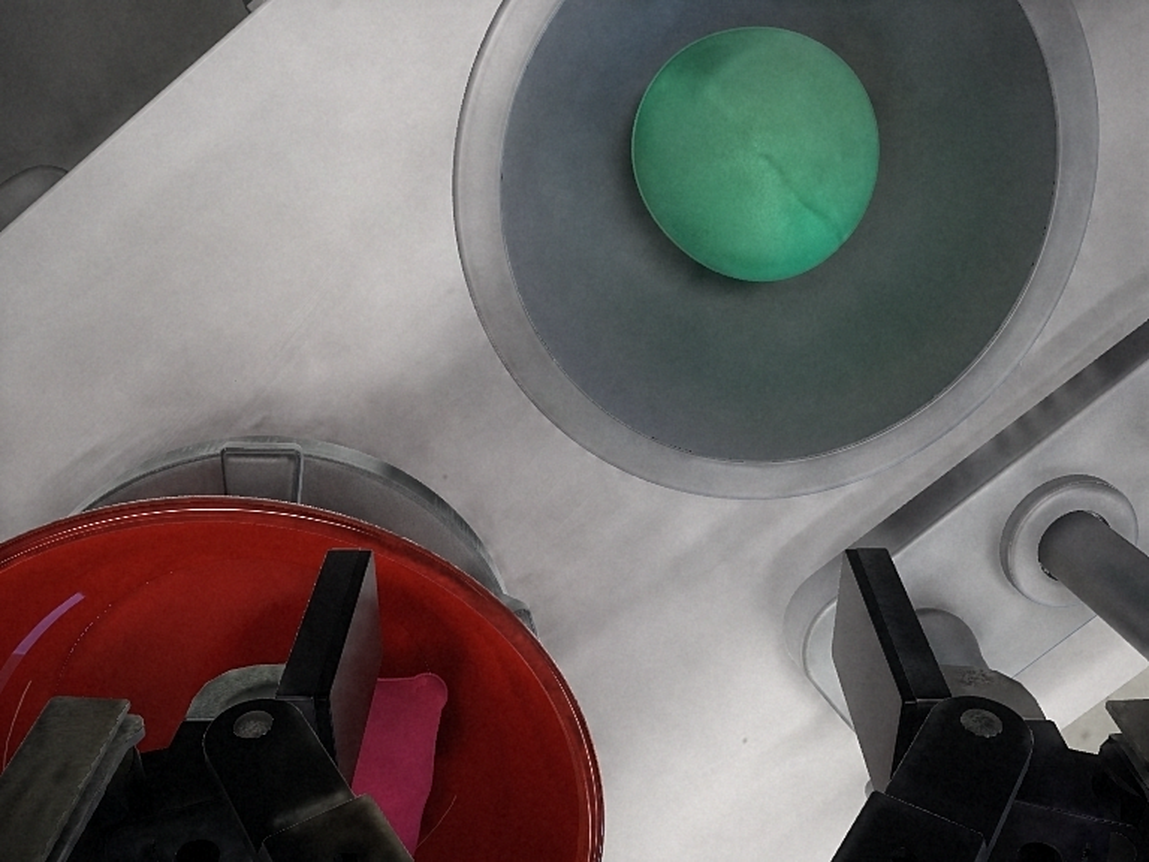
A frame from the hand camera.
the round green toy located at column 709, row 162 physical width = 64 mm
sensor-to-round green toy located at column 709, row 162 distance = 289 mm
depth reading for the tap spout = 297 mm
